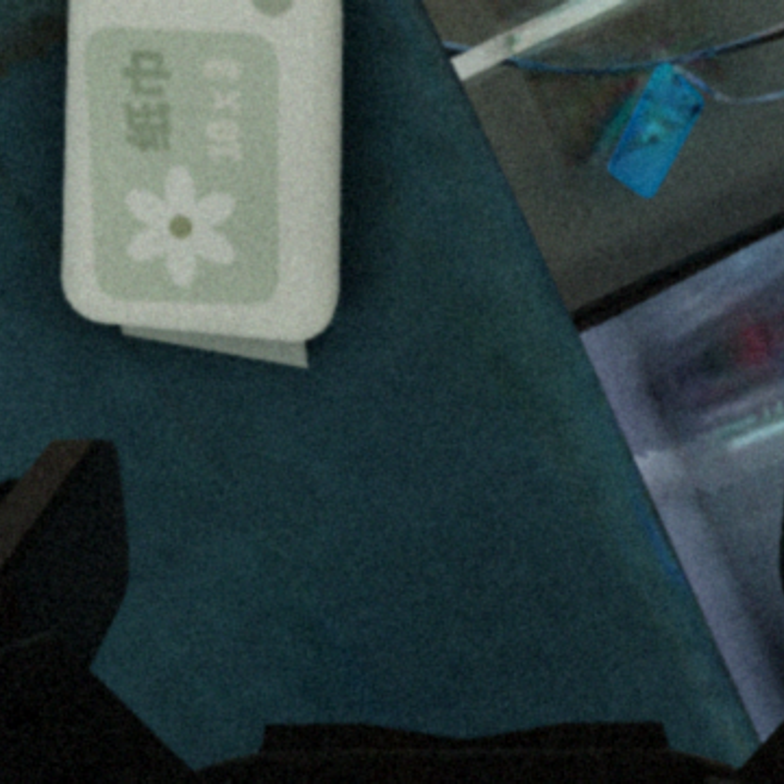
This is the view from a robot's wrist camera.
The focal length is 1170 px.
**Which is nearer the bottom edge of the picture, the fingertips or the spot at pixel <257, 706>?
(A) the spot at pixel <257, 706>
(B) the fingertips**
A

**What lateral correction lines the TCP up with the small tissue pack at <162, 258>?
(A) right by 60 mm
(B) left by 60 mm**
B

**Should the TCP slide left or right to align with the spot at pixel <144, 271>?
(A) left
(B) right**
A

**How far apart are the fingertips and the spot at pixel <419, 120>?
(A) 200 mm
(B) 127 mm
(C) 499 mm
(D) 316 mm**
B

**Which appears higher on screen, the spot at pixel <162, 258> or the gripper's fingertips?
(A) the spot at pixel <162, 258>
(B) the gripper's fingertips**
A

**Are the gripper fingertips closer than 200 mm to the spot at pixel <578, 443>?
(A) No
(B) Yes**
B

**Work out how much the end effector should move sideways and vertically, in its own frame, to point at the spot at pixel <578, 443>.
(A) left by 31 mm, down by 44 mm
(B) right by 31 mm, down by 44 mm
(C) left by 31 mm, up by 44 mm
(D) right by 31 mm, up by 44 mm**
B

